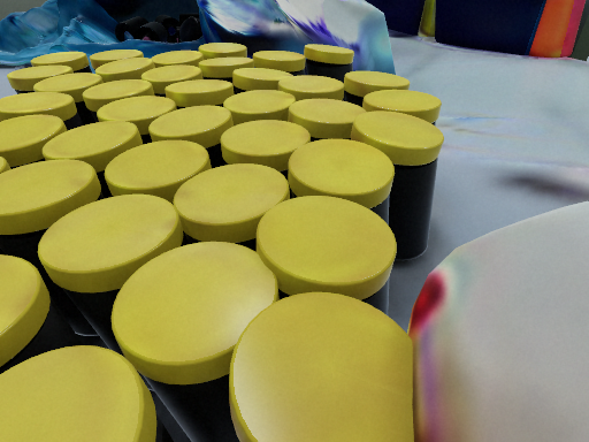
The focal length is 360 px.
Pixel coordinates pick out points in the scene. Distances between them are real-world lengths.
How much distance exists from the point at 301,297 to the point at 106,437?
0.036m

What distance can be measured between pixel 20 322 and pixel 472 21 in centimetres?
51.7

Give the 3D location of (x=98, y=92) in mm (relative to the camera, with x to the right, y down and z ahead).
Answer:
(-94, -61, 173)

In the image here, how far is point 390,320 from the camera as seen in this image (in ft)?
0.216

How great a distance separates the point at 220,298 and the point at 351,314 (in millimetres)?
25

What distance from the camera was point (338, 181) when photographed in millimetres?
103

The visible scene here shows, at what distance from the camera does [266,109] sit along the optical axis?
0.494ft

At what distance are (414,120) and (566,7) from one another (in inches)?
14.99

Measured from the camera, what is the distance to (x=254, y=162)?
11.8 cm

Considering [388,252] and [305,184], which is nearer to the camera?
[388,252]

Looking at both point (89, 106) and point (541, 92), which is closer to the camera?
point (89, 106)

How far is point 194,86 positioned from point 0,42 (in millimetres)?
432

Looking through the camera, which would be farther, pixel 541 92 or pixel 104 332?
pixel 541 92

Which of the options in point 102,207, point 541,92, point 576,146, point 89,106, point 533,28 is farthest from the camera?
point 533,28

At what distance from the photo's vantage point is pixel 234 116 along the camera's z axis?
15.2 cm

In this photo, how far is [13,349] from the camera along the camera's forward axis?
6.6cm

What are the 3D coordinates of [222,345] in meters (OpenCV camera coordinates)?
(-0.012, 0.021, 0.061)

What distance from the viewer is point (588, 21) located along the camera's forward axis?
1.348 feet

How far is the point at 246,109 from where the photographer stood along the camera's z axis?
15.2cm

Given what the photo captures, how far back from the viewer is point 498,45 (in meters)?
0.425

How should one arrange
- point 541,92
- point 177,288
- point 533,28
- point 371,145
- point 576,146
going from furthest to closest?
point 533,28, point 541,92, point 576,146, point 371,145, point 177,288

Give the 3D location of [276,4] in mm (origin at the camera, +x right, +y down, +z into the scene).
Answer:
(-14, -175, 294)

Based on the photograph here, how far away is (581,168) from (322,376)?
229 mm
